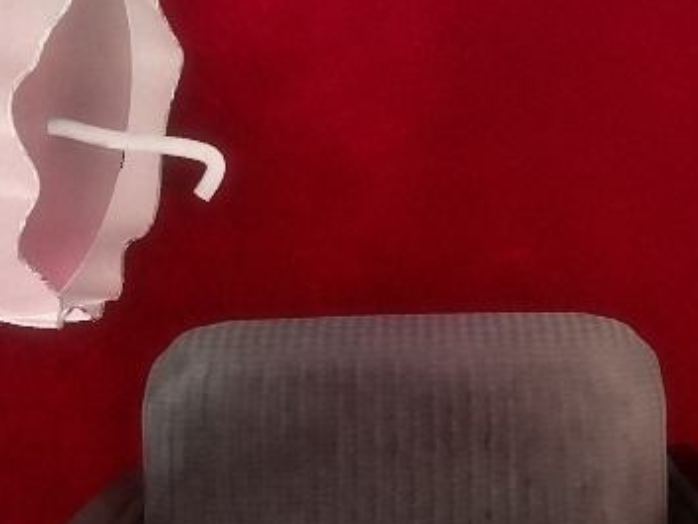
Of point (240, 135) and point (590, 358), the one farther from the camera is point (240, 135).
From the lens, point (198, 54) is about 5.8 inches away.
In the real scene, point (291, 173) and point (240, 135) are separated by 0.4 inches, point to point.
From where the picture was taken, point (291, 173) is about 5.7 inches away.
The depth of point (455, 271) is 5.6 inches.
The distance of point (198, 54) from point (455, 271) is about 2.0 inches.
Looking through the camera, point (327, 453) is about 3.8 inches away.
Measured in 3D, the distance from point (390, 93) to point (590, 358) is 2.5 inches.
